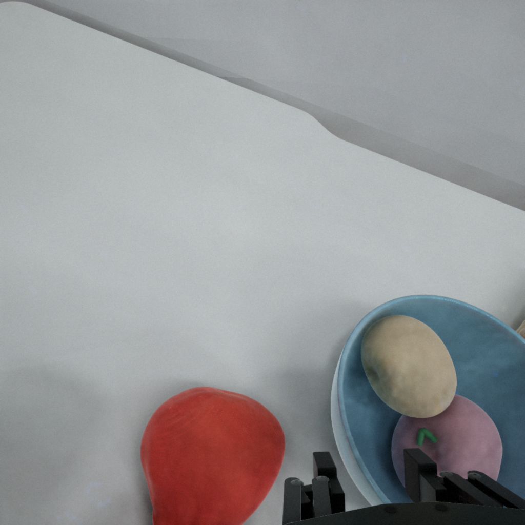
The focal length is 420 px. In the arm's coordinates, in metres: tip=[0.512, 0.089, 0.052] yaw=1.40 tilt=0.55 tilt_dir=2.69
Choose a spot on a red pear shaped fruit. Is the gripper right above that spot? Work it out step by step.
Red pear shaped fruit: at (223, 444)
Where the gripper would land: (305, 497)
Offset right in the image ≈ -0.060 m
Offset up in the image ≈ 0.019 m
Image right, in the arm's axes = (cos(yaw), sin(yaw)) = (cos(1.40), sin(1.40)) = (0.170, 0.985)
Image up, in the arm's axes = (-sin(yaw), cos(yaw)) = (-0.985, 0.170)
Move = offset right * image right + offset up * image up = -0.060 * (0.170, 0.985) + 0.019 * (-0.985, 0.170) = (-0.029, -0.056) m
Goal = tip + move = (0.512, 0.089) + (-0.029, -0.056) = (0.483, 0.033) m
Distance to move = sqrt((-0.029)^2 + (-0.056)^2) = 0.063 m
Lined up (within 0.02 m)? 0.063 >= 0.02, so no
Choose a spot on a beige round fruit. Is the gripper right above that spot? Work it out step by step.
Beige round fruit: at (423, 379)
Where the gripper would land: (305, 497)
Offset right in the image ≈ 0.054 m
Offset up in the image ≈ 0.052 m
Image right, in the arm's axes = (cos(yaw), sin(yaw)) = (cos(1.40), sin(1.40)) = (0.170, 0.985)
Image up, in the arm's axes = (-sin(yaw), cos(yaw)) = (-0.985, 0.170)
Move = offset right * image right + offset up * image up = 0.054 * (0.170, 0.985) + 0.052 * (-0.985, 0.170) = (-0.042, 0.062) m
Goal = tip + move = (0.512, 0.089) + (-0.042, 0.062) = (0.470, 0.151) m
Distance to move = sqrt((-0.042)^2 + 0.062^2) = 0.075 m
Lined up (within 0.02 m)? 0.075 >= 0.02, so no
